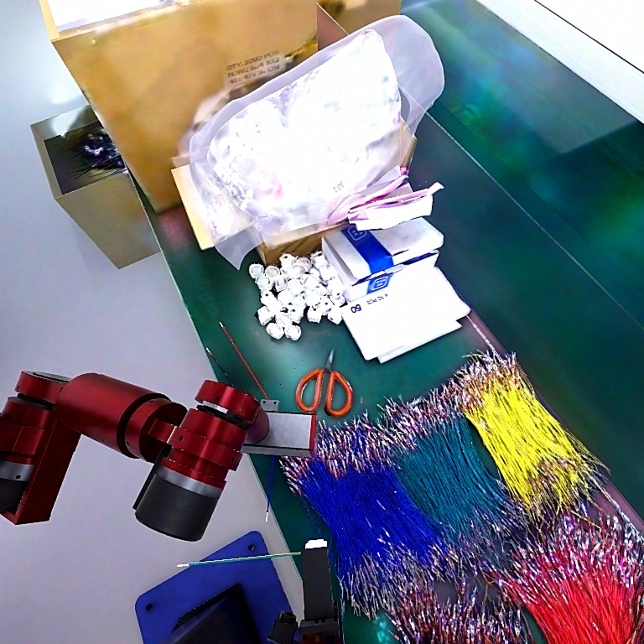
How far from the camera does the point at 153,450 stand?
1.143 ft

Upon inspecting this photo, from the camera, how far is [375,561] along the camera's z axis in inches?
21.27

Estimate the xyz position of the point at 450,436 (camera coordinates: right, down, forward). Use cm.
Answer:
(20.6, 18.3, 60.9)

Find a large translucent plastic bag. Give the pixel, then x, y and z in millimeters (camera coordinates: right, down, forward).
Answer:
(330, 137), at (14, -287, 594)

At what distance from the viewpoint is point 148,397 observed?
0.372 metres

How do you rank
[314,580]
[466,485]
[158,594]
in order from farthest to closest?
[158,594] > [466,485] > [314,580]

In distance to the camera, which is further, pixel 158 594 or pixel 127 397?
pixel 158 594

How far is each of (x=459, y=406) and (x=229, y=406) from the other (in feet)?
1.439

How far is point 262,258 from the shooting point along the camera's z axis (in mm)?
769

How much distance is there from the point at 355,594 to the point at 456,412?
11.88 inches

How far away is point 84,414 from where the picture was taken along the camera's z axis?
374mm

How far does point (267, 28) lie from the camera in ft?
2.123

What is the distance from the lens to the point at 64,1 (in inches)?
21.89

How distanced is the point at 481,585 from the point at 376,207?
0.557 meters

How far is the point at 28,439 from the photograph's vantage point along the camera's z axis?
41.5 cm

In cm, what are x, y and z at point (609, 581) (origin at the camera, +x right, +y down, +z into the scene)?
(38.1, 34.4, 50.5)

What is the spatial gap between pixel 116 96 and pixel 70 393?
0.510 m

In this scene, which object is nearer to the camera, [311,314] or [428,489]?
[428,489]
